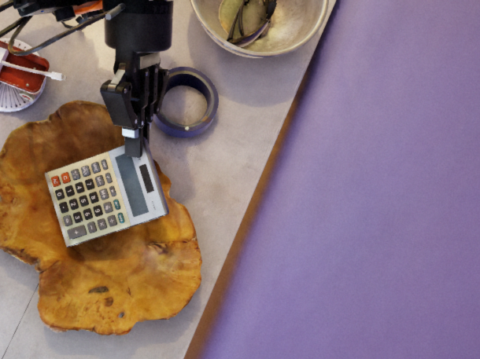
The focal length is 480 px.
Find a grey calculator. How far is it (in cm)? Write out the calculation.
Pixel: (117, 192)
Edges: (55, 208), (158, 175)
Size in the image = sqrt((158 - 55)**2 + (208 - 175)**2) = 108 px
Physical size ~ 14.1 cm
Distance from the camera = focal length * physical size / size in the image = 480 * 14.1 / 108 = 62.7 cm
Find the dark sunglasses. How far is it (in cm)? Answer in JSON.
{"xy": [269, 12], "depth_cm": 70.6}
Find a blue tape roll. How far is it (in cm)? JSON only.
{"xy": [211, 93], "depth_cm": 67.9}
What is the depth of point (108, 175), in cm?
60.1
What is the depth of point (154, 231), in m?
0.638
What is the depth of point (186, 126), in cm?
66.9
